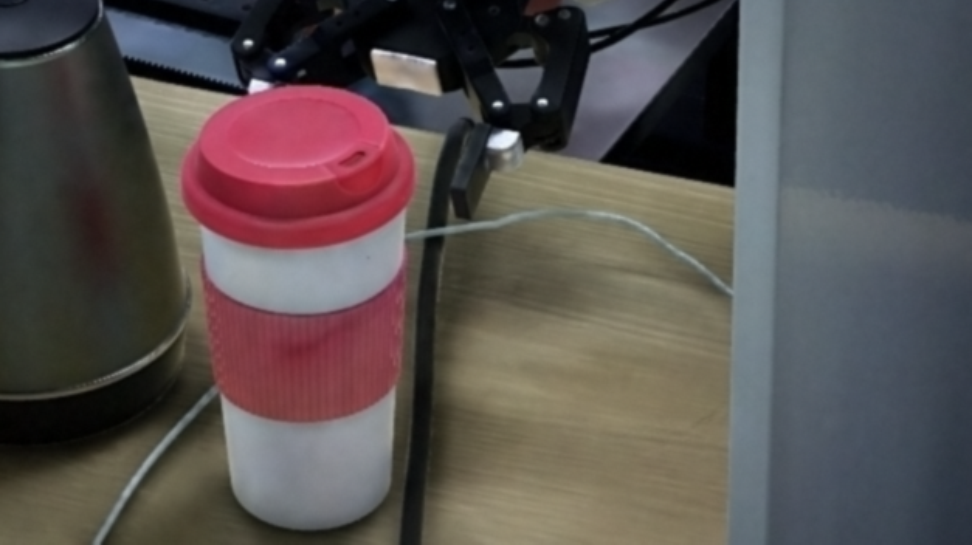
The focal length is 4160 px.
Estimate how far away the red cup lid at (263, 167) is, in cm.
168.9
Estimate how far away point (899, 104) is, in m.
1.195
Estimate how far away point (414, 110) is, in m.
2.158
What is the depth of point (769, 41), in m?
1.045
